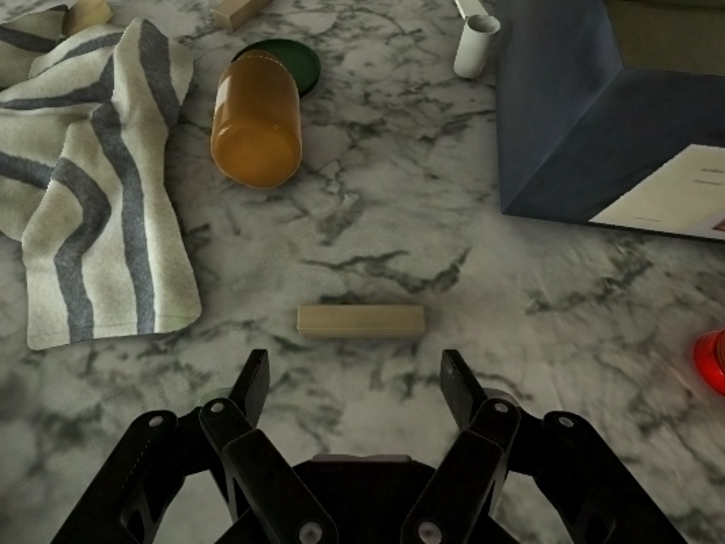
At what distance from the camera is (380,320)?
19.0 cm

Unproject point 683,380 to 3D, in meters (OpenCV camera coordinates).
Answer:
(0.197, 0.067, 0.214)

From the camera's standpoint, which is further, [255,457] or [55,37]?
[55,37]

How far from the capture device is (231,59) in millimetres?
310

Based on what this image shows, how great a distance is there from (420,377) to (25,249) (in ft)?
0.914

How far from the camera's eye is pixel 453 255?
238 millimetres

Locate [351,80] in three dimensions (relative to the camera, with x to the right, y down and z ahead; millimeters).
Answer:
(-12, -183, 306)

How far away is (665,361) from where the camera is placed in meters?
0.218

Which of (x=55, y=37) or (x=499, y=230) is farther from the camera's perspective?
(x=55, y=37)

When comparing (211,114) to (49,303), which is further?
(211,114)

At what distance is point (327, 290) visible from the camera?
8.71 inches

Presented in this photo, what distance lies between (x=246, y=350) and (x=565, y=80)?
0.246 metres

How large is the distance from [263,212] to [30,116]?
18.4 cm

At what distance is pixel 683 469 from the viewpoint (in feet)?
0.636

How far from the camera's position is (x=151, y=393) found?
187 millimetres

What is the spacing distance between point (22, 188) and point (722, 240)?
1.662 feet

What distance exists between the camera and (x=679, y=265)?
0.809 feet

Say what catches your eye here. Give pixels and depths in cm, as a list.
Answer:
- scoop (478, 21): 29.2 cm
- wooden block (369, 324): 18.9 cm
- striped cloth (93, 150): 21.6 cm
